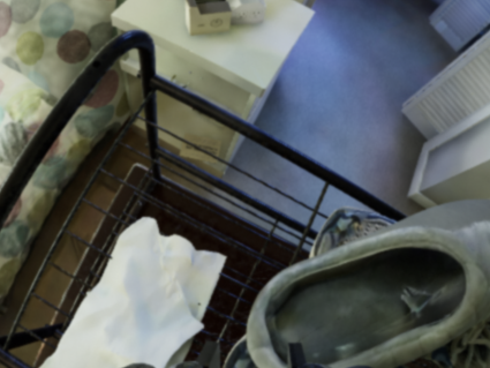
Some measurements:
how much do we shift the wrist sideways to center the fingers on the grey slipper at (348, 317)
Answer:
6.4 centimetres to the right
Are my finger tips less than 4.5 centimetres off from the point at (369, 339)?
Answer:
no
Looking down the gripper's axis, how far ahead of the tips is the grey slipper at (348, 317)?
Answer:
around 5.2 centimetres
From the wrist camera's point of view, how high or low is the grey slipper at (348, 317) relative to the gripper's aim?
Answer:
0.9 centimetres up
